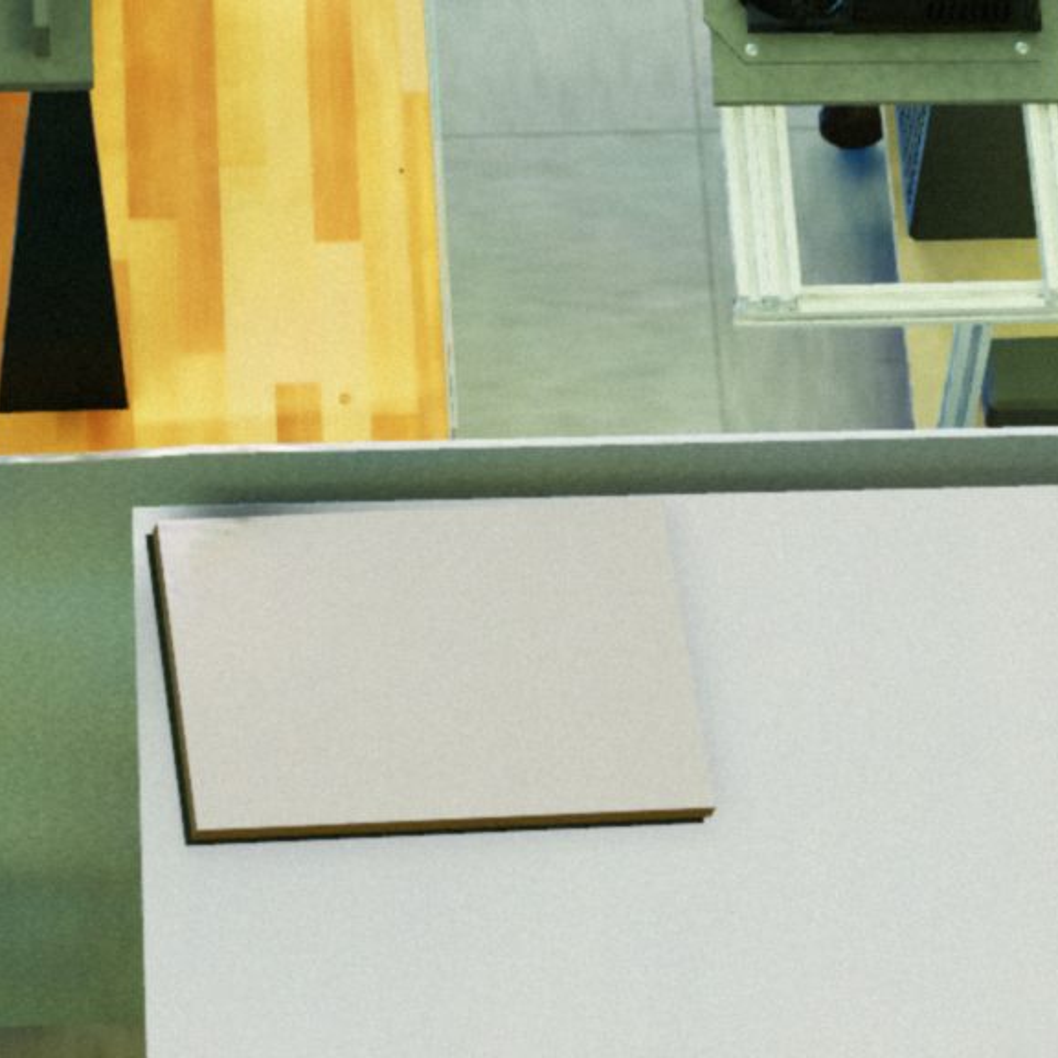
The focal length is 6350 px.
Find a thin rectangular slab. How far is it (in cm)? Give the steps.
Location: (526, 634)
Edge pixels: (165, 683), (690, 660)
Apparent size = √((690 − 165)² + (683 − 660)²) = 526 px
True size ≈ 30.7 cm
Depth = focal length × true size ÷ apparent size = 6350 × 30.7 ÷ 526 = 370.6 cm
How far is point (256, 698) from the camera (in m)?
3.704
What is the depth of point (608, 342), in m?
4.685
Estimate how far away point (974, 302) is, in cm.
400.9
